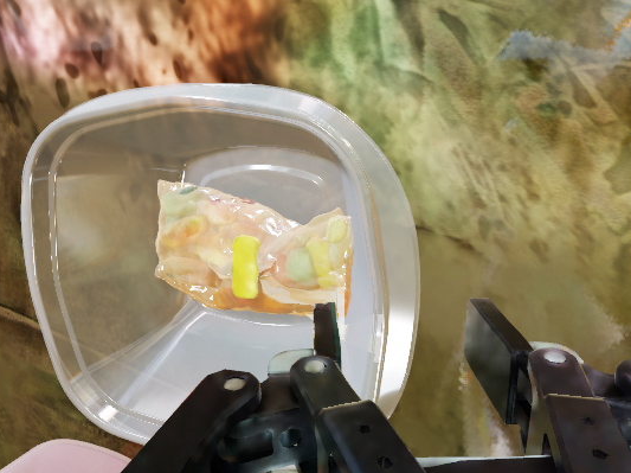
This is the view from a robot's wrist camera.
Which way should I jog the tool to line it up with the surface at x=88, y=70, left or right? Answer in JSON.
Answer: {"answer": "left"}
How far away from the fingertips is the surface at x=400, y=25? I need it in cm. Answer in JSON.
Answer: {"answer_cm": 15.0}
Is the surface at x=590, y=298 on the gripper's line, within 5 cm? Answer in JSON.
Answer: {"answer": false}
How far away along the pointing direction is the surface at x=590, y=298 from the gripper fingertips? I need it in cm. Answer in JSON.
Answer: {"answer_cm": 8.0}
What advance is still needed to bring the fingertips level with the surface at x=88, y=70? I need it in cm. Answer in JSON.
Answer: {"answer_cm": 15.4}
